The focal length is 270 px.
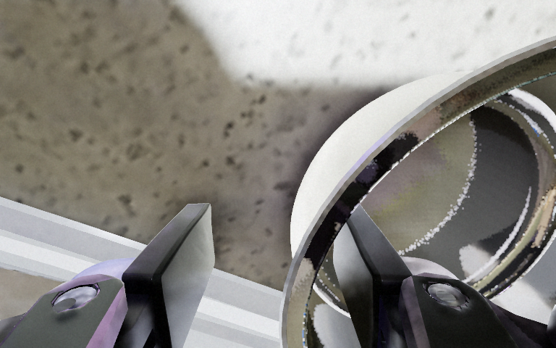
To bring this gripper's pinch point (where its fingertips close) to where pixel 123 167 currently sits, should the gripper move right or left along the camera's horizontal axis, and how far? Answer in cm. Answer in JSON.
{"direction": "left", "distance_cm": 4.6}

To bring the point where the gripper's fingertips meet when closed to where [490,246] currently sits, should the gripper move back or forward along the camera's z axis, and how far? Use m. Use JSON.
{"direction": "forward", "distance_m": 0.018}

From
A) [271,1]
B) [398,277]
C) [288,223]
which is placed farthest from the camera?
[288,223]

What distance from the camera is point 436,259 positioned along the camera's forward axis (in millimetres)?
106

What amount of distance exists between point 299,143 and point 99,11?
0.207 feet

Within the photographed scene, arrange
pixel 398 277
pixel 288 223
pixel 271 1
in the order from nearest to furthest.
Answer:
1. pixel 398 277
2. pixel 271 1
3. pixel 288 223

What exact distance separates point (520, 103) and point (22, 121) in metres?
0.146

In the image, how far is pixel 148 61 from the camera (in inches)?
2.92

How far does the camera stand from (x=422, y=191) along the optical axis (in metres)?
0.094

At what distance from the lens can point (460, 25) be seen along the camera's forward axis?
0.256 feet

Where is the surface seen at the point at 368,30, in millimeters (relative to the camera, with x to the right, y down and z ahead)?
(25, -40, 76)

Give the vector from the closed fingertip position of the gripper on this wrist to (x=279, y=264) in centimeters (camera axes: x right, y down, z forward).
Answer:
(0.3, 1.5, 1.4)

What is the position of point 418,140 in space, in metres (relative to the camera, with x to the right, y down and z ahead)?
(0.022, -0.005, 0.042)

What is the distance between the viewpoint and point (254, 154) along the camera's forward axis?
0.282 feet

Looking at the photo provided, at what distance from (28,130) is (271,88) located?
7.0 centimetres

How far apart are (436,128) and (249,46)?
2.13 inches

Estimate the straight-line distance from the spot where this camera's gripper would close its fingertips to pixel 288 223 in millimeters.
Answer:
10

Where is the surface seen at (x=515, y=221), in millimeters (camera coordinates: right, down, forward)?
(89, 18, 103)

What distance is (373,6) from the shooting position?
0.244ft

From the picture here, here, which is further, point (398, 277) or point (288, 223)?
point (288, 223)

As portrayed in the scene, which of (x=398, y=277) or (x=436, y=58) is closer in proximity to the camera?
(x=398, y=277)

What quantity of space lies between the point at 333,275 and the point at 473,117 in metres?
0.072

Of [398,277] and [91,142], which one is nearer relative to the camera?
[398,277]

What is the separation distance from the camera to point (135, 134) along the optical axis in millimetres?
81

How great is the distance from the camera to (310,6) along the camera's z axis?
0.240ft

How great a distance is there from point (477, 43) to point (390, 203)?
0.178 feet

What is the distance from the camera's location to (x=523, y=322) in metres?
0.043
